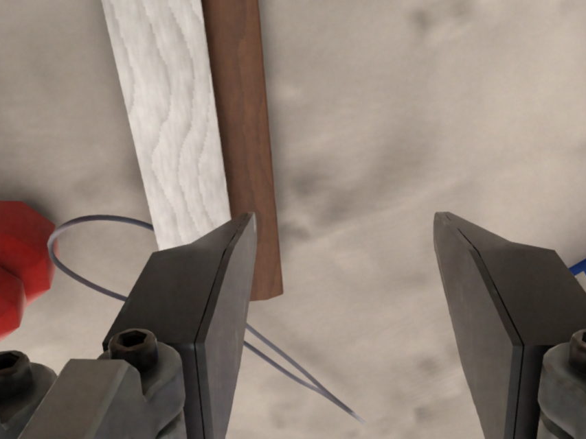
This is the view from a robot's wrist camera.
3D dist the red two-lobed ornament at (14, 271) to the point at (192, 169) (inches):
2.4
distance camera to the point at (161, 108) (inches):
6.3
camera depth of the red two-lobed ornament at (14, 271) (inches):
7.3
